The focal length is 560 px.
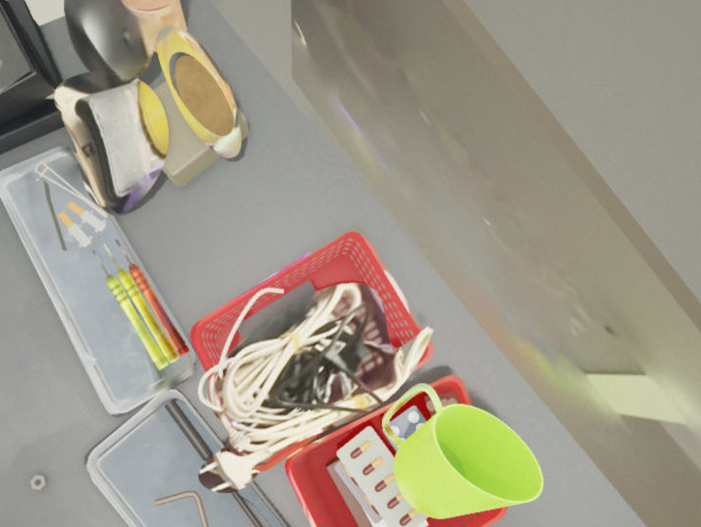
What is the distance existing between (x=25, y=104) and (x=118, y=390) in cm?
27.0

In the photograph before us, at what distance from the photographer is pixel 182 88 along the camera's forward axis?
20.11 inches

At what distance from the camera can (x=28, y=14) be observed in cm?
52.3

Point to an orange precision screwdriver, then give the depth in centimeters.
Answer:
[175, 340], 49.5 centimeters

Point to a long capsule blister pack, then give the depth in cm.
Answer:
[366, 444], 47.4 cm

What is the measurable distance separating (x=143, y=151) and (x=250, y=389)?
232 millimetres

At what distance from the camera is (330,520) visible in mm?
483

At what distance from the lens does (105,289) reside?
1.661ft

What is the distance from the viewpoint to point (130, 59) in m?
0.501

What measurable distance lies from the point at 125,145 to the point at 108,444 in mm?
264

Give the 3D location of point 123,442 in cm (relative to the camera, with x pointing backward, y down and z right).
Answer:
(-48.5, 15.6, -19.9)

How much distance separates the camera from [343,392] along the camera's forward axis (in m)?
0.455

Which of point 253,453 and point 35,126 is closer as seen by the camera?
point 253,453

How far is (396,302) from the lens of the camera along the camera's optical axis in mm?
491

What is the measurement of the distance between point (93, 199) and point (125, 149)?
0.061 metres

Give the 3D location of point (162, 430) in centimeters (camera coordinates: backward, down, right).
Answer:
(-49.0, 14.7, -16.6)

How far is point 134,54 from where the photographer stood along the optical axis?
1.646 feet

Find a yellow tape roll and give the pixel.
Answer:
(204, 96)

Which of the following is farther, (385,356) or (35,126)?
(35,126)
